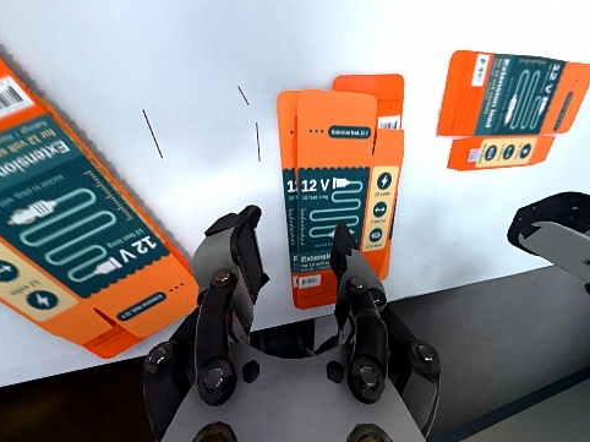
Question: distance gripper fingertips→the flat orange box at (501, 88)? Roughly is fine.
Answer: 38 cm

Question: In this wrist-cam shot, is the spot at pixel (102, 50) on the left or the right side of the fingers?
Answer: Left

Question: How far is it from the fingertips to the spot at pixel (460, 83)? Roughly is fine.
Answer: 32 cm

